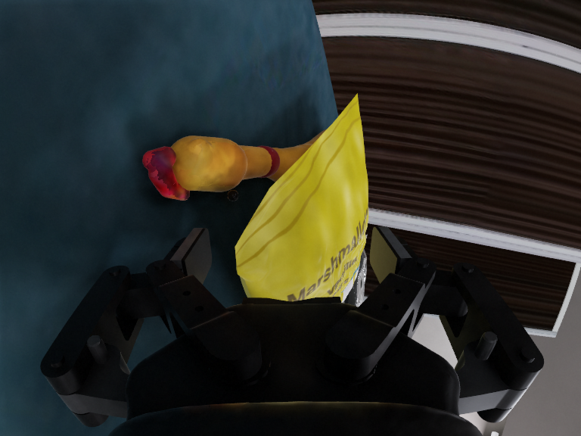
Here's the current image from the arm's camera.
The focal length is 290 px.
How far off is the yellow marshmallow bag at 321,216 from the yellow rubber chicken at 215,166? 8.4 cm
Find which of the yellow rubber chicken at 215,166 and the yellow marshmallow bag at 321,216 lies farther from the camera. the yellow marshmallow bag
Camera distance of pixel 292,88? 24.7 cm
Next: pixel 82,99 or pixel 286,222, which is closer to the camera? pixel 82,99
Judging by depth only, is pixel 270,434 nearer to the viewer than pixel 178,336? yes
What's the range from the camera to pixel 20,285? 7.0 cm
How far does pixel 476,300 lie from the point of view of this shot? 7.8 cm
